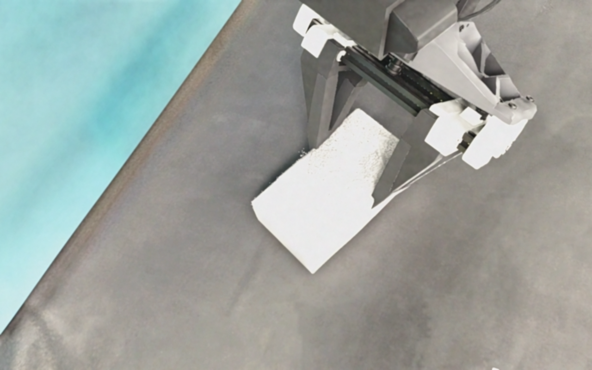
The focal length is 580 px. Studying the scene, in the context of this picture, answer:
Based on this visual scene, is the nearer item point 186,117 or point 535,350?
point 535,350

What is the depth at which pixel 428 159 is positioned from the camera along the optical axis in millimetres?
328

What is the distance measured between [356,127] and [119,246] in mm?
187

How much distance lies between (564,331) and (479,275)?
2.37 inches

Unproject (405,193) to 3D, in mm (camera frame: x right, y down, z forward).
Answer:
(78, 6, 417)

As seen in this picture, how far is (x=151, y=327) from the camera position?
387mm

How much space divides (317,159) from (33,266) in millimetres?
202

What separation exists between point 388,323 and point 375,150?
114 mm

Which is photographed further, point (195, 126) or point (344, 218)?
point (195, 126)

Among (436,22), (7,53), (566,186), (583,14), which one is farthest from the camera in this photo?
(583,14)

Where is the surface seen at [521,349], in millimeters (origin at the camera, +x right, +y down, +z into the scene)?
(140, 102, 362)

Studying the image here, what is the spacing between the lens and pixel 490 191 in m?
0.41

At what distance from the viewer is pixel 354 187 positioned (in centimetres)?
38.6

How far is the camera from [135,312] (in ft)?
1.29

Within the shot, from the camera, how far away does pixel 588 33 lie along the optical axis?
0.47 metres

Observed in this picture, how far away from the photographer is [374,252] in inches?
15.68

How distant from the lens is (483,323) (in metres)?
0.37
